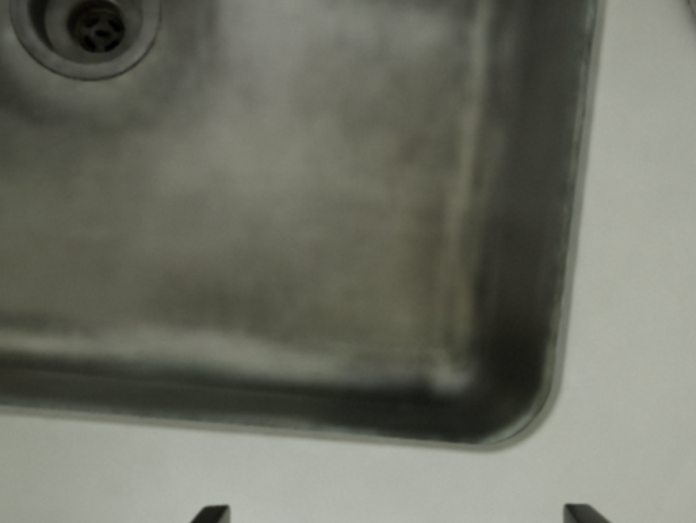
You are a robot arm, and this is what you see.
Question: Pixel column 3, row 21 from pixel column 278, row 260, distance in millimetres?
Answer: Looks like 284 millimeters.

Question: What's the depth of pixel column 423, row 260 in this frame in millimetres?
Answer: 548 millimeters or so.

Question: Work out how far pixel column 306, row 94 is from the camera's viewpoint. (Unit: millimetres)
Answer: Pixel column 306, row 94 sits about 534 millimeters away.

